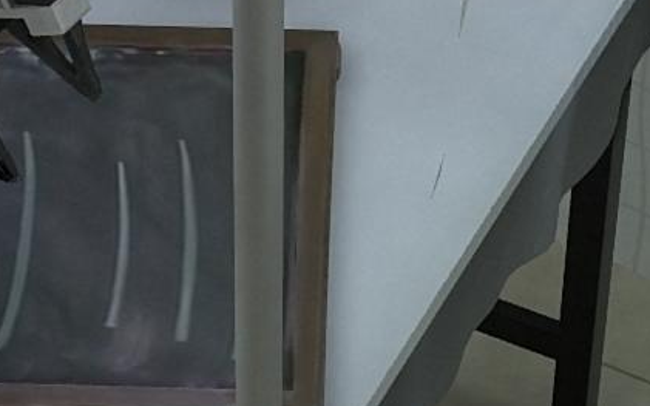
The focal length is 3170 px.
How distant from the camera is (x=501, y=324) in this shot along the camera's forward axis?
3.023m

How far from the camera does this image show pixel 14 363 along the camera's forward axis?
2183 mm

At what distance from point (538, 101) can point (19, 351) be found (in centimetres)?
46.3

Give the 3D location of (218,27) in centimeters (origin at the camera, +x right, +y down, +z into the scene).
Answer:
(-8.3, -13.7, 245.6)

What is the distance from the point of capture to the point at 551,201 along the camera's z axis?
2.478 m

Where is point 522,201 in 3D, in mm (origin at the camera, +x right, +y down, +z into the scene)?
(151, -1, 2413)

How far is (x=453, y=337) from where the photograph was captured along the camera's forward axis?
92.53 inches

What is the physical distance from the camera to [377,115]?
2386 millimetres

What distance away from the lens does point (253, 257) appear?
1.431 meters

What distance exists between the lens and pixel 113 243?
2268 mm

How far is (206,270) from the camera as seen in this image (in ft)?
7.380

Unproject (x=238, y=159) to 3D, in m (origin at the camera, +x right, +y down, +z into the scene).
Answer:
(-0.038, -0.019, 1.395)

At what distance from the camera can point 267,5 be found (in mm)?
1327
